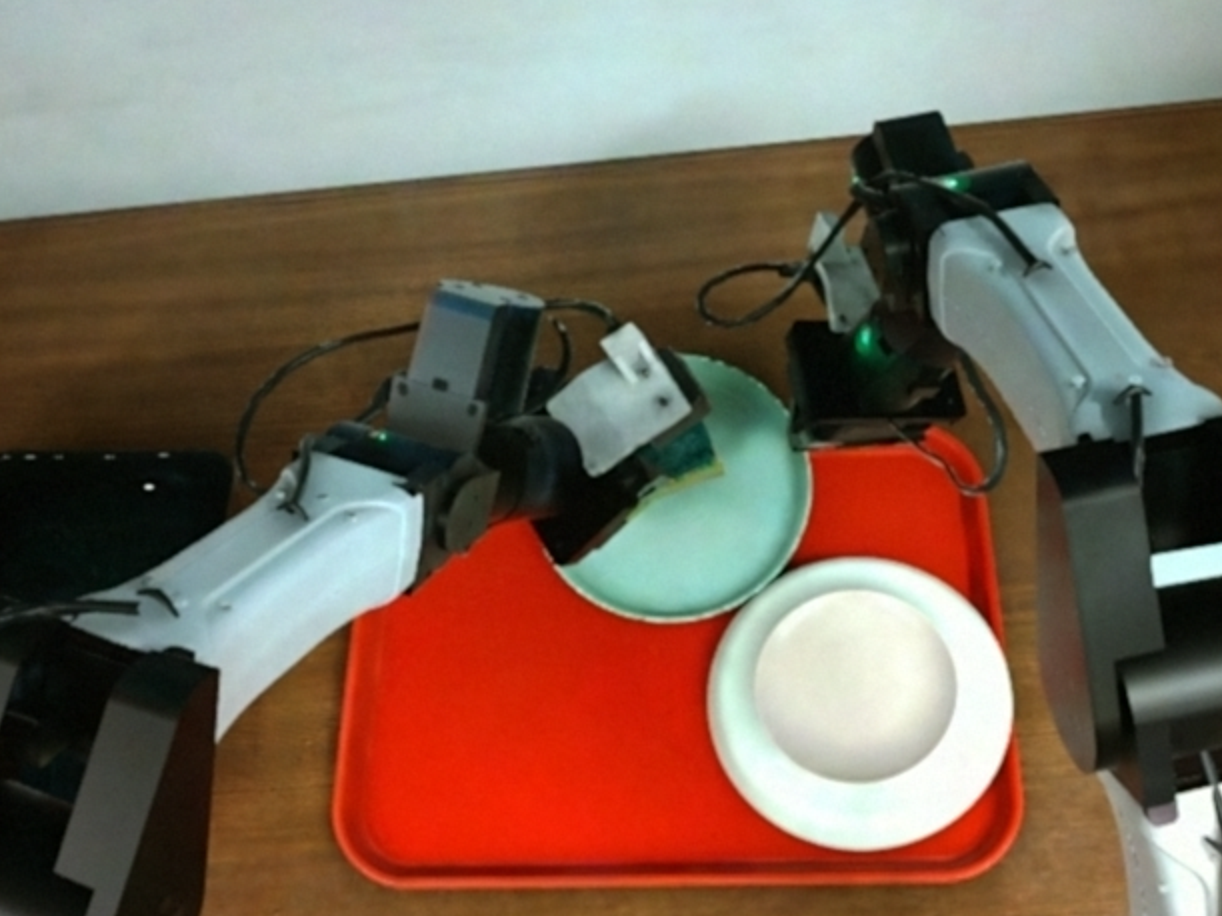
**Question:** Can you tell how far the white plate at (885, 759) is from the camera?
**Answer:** 33.9 inches

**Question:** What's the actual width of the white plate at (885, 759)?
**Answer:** 7.1 inches

